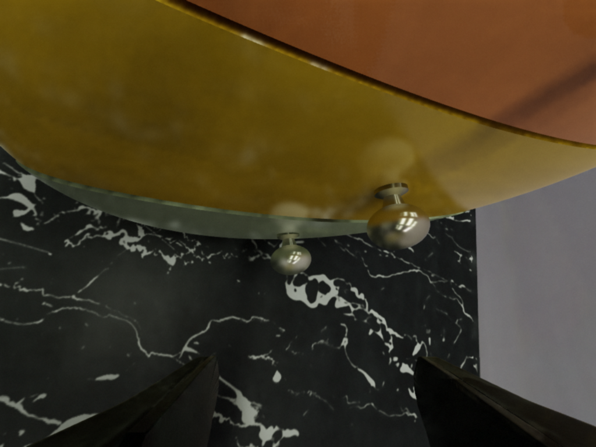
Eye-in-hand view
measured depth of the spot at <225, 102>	7.8 cm
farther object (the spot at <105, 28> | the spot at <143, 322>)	the spot at <143, 322>
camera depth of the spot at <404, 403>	27.3 cm
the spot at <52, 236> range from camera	19.2 cm
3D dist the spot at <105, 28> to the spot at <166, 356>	18.1 cm
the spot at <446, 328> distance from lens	31.7 cm
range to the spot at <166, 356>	20.2 cm
